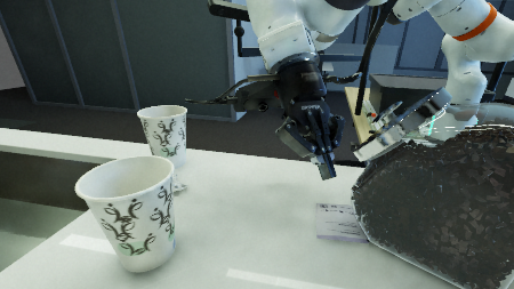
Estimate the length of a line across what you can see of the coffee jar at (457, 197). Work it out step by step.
True size ≈ 19.8 cm
Edge pixels: (422, 268), (504, 104)
Size in the image = √((504 − 422)² + (268 − 104)²) = 183 px
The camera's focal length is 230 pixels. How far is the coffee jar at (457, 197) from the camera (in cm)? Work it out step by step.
Distance = focal length × true size ÷ size in the image = 230 × 19.8 ÷ 183 = 24.9 cm
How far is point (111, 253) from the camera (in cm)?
29.4
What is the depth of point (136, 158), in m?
0.284
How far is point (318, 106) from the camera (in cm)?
36.9
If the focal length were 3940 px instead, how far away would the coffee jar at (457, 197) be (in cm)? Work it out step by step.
Distance = focal length × true size ÷ size in the image = 3940 × 19.8 ÷ 183 = 426.3 cm
